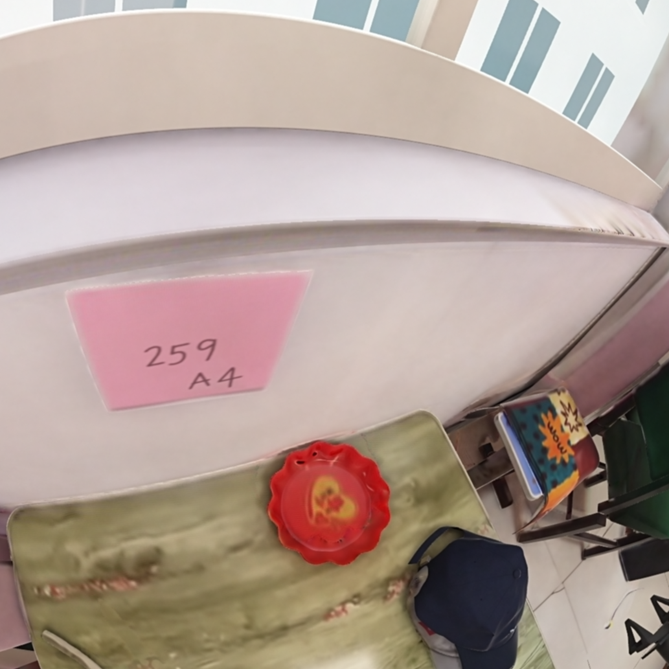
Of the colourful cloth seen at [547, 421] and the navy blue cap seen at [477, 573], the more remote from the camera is the colourful cloth.
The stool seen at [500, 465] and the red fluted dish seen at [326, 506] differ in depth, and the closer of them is the red fluted dish.
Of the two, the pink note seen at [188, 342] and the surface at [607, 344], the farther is the surface at [607, 344].
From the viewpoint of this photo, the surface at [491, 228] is 215 millimetres away.
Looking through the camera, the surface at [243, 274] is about 197 millimetres away.
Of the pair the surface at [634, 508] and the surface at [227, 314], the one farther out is the surface at [634, 508].
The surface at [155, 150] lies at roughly 163 millimetres from the camera.
